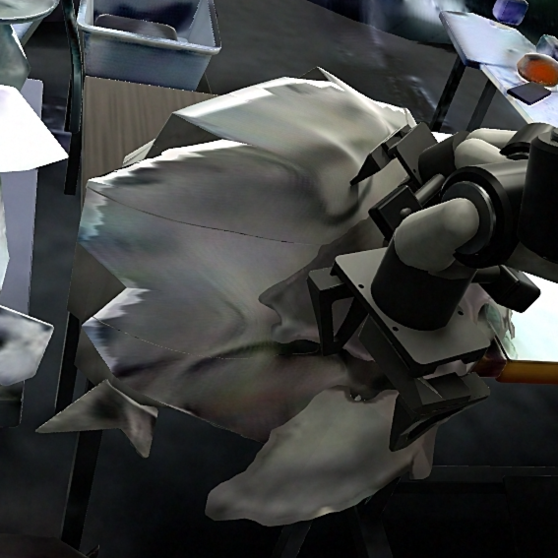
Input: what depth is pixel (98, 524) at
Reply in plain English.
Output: It's 153.6 centimetres away.
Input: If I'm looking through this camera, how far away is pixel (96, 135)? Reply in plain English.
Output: It's roughly 117.0 centimetres from the lens.
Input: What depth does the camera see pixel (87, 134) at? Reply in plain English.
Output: It's 116.5 centimetres away.
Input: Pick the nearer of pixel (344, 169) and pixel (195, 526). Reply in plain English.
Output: Going with pixel (344, 169).
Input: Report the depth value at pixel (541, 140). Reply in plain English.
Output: Somewhere near 42.4 centimetres.
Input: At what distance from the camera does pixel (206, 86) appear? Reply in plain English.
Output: Roughly 222.2 centimetres from the viewpoint.
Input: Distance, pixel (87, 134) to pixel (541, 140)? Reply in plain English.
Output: About 85.0 centimetres apart.
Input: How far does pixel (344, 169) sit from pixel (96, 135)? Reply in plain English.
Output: Somewhere around 42.1 centimetres.
